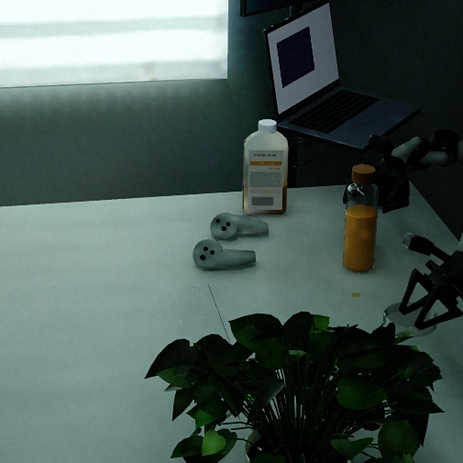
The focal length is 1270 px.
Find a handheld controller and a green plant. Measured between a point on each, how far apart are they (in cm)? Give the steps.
Handheld controller: pixel (203, 257), depth: about 262.2 cm
Green plant: pixel (408, 420), depth: about 183.2 cm
Offset in the image plane: about 40.1 cm
Depth offset = 262.2 - 183.2 = 79.0 cm
Distance = sqrt(offset in the image plane^2 + depth offset^2) = sqrt(40.1^2 + 79.0^2) = 88.6 cm
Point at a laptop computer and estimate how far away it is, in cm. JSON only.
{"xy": [309, 71], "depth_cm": 317.4}
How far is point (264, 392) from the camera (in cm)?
175.7
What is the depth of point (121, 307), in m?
2.481
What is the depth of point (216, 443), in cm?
172.6
